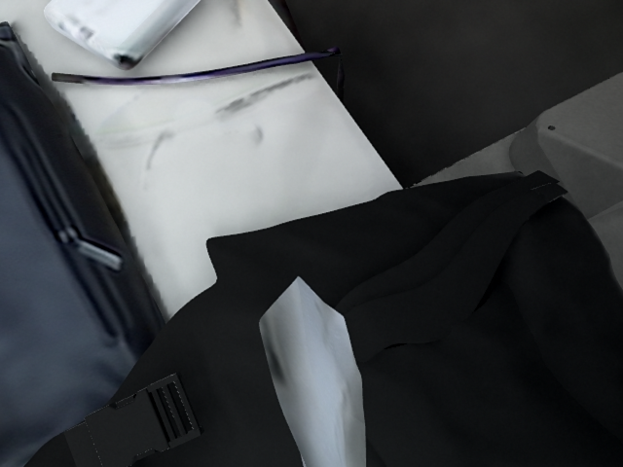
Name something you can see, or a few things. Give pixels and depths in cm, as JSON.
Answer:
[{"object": "thin whitish sheet", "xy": [313, 410], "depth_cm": 13.3}, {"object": "dark cord", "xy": [104, 80], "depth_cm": 37.5}]

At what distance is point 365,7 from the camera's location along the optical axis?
1.221 metres

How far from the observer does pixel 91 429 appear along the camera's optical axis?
24.5 cm

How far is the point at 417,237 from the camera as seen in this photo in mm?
307

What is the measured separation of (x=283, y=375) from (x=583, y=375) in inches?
8.66

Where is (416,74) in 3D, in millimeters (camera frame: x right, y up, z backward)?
(242, 368, -1190)

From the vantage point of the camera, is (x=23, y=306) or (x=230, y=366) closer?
(x=230, y=366)

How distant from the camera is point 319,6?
1.220 metres

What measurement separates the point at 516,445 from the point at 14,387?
0.939ft

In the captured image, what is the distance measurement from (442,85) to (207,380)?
1.062 m

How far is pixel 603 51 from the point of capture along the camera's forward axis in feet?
3.962

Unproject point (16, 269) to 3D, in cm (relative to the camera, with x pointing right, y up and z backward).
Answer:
(-18.3, -2.2, -32.2)

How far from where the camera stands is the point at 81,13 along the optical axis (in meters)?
0.365

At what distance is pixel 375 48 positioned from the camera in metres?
1.201

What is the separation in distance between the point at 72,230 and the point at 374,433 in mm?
224

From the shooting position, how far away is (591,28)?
3.997 feet

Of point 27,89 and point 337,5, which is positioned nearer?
point 27,89
